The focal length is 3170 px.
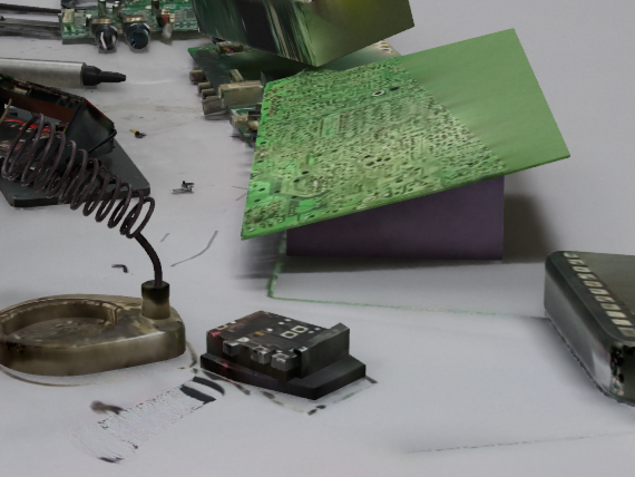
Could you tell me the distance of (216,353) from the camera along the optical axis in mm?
1618

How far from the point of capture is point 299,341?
1.607m

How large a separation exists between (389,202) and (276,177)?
10.1 centimetres

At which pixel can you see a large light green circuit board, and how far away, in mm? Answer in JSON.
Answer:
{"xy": [400, 163], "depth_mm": 1754}

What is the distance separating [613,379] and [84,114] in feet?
1.400

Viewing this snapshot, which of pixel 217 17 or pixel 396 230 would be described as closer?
pixel 396 230

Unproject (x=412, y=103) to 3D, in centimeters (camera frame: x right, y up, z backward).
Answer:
(5.5, 7.8, -183.3)

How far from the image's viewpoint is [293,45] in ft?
6.377

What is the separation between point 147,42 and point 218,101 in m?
0.153

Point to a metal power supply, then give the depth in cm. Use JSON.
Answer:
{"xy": [323, 22], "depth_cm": 192.0}

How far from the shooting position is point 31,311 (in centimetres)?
166.2

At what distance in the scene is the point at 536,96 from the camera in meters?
1.787

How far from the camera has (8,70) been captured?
2059 millimetres

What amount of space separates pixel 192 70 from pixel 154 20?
109mm

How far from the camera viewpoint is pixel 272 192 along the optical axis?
5.804 feet

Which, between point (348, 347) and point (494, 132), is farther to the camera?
point (494, 132)

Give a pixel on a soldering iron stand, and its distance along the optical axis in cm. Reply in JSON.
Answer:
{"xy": [52, 337], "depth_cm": 164.7}

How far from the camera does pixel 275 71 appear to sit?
201.3cm

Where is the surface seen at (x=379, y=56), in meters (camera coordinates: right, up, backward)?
(0.041, 0.120, -2.085)

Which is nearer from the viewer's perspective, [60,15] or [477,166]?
[477,166]

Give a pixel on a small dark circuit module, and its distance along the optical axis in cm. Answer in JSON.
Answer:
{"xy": [255, 351], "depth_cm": 159.1}
